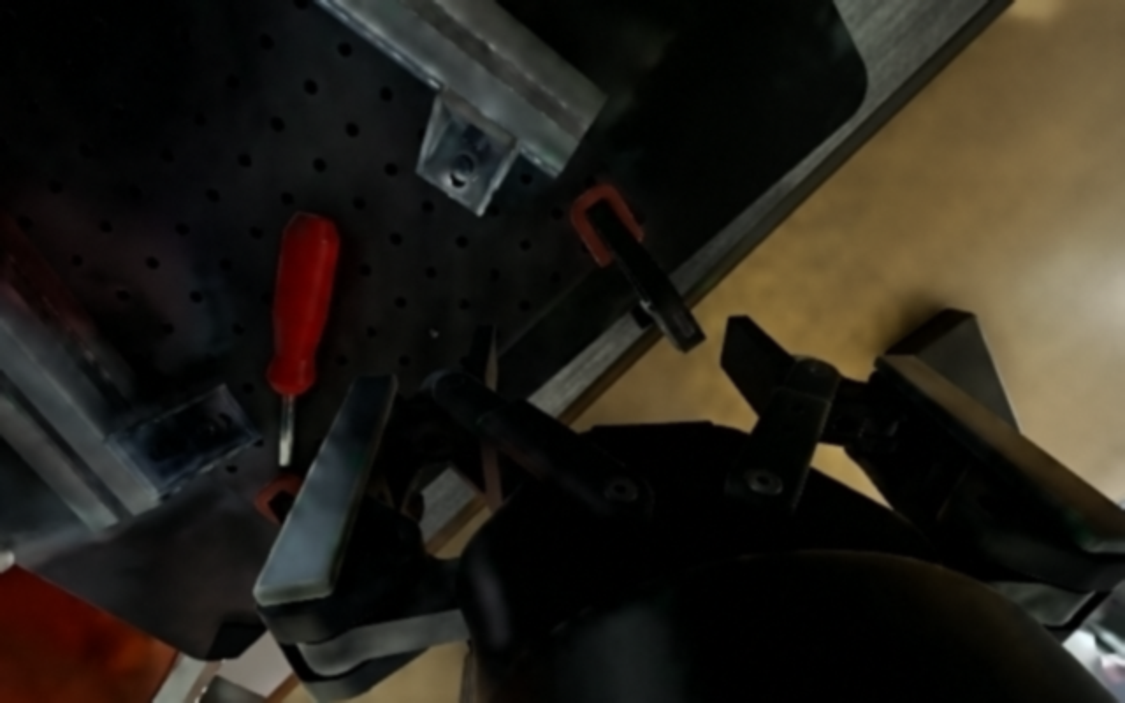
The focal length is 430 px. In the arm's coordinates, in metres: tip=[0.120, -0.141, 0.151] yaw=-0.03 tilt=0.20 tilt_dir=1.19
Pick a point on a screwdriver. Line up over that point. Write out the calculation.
Screwdriver: at (312, 287)
Going straight down, the gripper lands at: (571, 288)
Gap right in the picture: about -0.138 m
Gap up in the picture: about 0.012 m
Picture right, in the arm's axes = (cos(yaw), sin(yaw)) = (cos(-0.03), sin(-0.03)) = (1.000, -0.030)
Picture up, in the arm's axes = (-sin(yaw), cos(yaw)) = (0.030, 1.000)
Move = gap right * picture right + gap up * picture up = -0.138 * (1.000, -0.030) + 0.012 * (0.030, 1.000) = (-0.138, 0.016) m
New position = tip + move = (0.120, -0.141) + (-0.138, 0.016) = (-0.018, -0.125) m
Length of the move = sqrt((-0.138)^2 + 0.016^2) = 0.139 m
Lined up before moving (within 0.02 m)? 0.139 >= 0.02, so no
